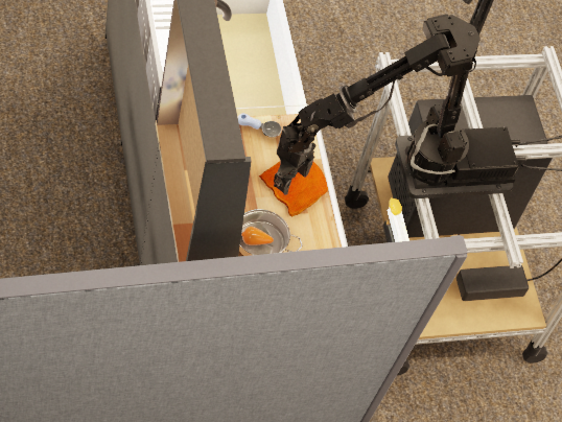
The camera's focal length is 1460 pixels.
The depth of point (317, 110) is 2.40 m.
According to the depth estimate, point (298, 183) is 2.61 m from the camera.
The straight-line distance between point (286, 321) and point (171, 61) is 0.49 m.
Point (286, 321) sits 2.40 m from the camera.
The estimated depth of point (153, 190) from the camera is 2.82 m.
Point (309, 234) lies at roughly 2.57 m from the camera.
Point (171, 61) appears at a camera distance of 2.51 m.
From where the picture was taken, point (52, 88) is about 3.32 m away.
